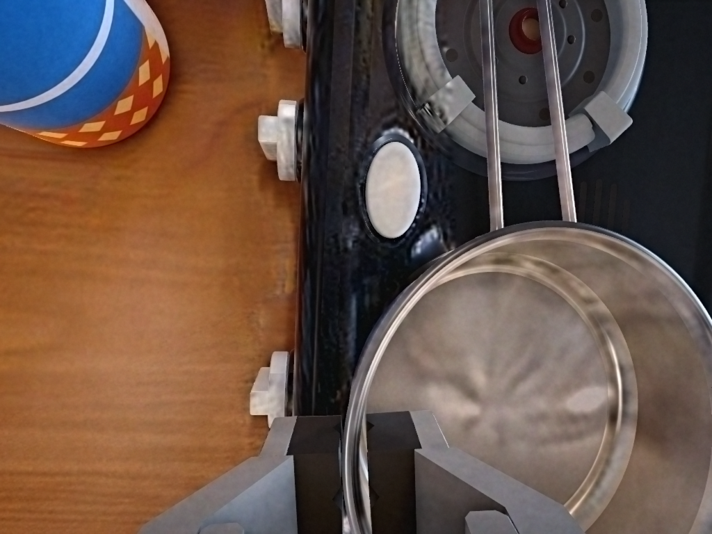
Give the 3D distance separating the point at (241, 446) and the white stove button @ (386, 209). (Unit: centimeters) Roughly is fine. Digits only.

12

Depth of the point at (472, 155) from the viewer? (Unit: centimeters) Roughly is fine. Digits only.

12

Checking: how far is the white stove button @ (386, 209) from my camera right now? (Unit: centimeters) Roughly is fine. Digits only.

12

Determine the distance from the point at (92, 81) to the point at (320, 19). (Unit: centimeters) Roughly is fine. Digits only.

7

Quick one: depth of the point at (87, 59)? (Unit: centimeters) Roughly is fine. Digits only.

10

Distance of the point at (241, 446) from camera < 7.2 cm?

No

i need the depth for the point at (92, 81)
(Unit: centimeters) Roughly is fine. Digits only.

11

